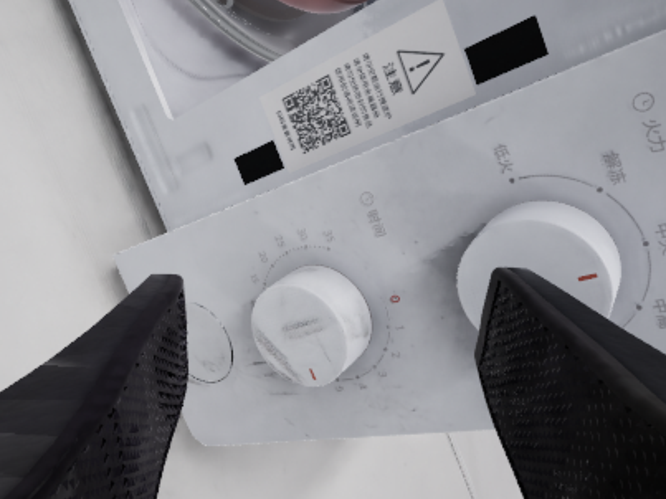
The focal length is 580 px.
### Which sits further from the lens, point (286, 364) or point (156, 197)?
point (156, 197)

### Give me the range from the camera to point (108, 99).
about 29 centimeters

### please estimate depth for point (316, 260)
about 19 centimeters

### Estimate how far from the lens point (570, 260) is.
about 14 centimeters

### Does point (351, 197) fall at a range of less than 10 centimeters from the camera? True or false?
false

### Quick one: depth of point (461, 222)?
about 17 centimeters

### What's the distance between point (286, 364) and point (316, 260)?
about 4 centimeters

